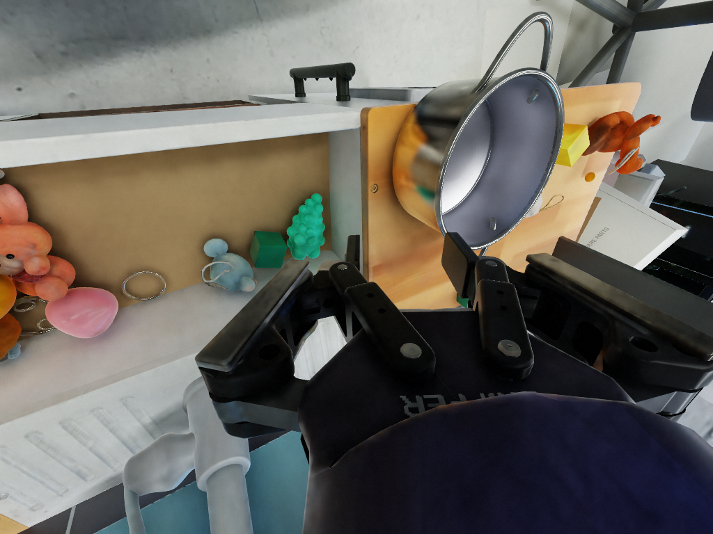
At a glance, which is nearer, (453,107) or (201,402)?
(453,107)

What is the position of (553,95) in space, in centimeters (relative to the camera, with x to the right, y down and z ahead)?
(13.7, -11.9, 19.6)

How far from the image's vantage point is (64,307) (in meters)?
0.219

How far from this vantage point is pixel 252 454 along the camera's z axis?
9.43 inches

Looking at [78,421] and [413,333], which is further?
[78,421]

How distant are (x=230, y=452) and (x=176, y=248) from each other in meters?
0.189

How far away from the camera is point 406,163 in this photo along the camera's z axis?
21.1 centimetres

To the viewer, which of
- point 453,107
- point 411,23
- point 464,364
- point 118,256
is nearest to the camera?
point 464,364

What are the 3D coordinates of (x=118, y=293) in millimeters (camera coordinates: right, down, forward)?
(-229, 25, 271)

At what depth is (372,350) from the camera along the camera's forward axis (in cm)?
8.2

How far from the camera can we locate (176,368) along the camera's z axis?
226 millimetres

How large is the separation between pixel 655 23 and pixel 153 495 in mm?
1590

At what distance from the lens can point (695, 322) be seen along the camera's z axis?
331 mm

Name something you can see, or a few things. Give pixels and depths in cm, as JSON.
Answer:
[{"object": "orange toy", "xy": [623, 126], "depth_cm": 31.3}, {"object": "light blue toy", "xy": [237, 268], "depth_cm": 28.4}, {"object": "pink rounded toy", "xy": [80, 320], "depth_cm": 22.3}, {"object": "tap spout", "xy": [229, 517], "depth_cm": 17.2}, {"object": "steel pot", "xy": [464, 164], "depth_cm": 26.6}]

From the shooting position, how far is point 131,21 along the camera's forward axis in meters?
0.504

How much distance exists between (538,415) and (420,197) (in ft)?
0.619

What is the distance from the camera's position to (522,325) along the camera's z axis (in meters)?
0.081

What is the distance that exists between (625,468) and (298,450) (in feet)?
0.857
